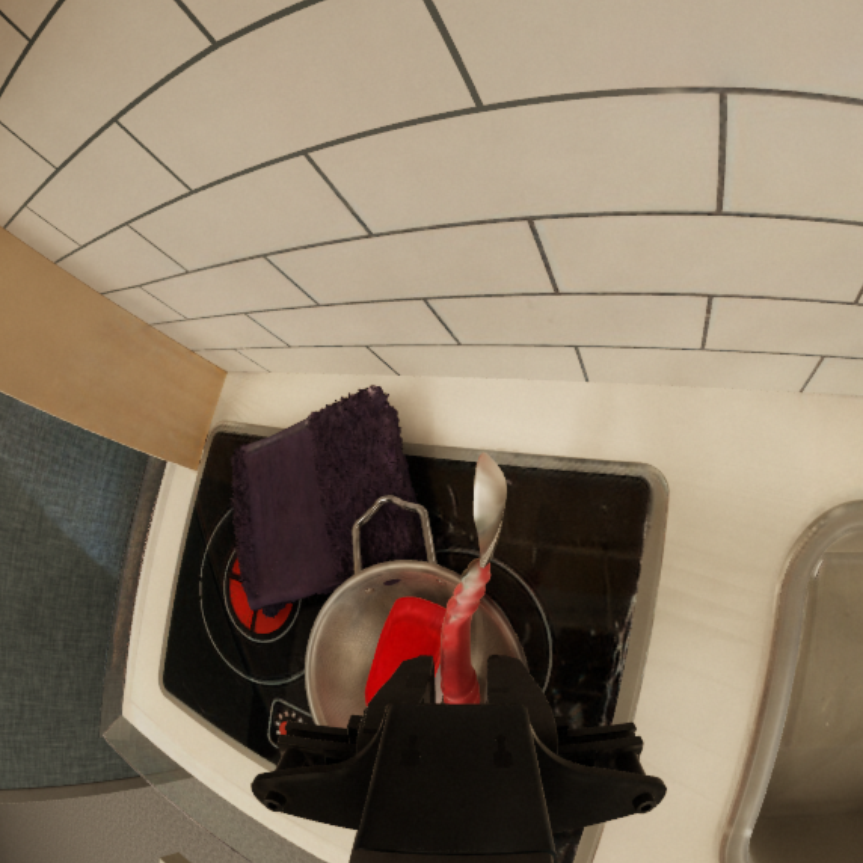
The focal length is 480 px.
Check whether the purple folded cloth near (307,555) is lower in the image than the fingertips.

No.

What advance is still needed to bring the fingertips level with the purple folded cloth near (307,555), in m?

0.059 meters.

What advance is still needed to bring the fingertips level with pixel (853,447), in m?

0.013 meters.

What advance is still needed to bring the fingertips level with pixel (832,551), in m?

0.043 meters.

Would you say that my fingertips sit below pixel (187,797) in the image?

No.

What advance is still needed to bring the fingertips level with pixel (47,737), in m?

0.075 meters.

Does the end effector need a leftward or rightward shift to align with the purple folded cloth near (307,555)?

Left.

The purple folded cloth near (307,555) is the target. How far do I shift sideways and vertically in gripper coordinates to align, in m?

Left 0.071 meters / up 0.024 meters.

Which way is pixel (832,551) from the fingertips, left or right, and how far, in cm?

Right 19.2 centimeters.

